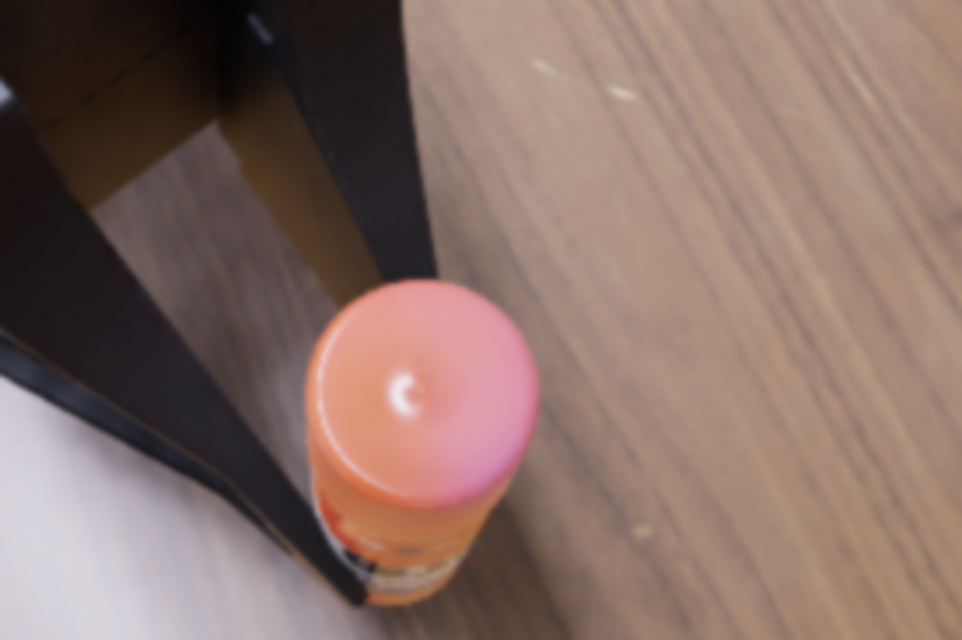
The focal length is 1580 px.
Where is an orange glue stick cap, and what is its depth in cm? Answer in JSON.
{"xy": [463, 396], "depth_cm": 18.0}
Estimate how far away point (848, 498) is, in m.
0.316
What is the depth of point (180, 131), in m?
0.267
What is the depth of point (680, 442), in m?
0.319
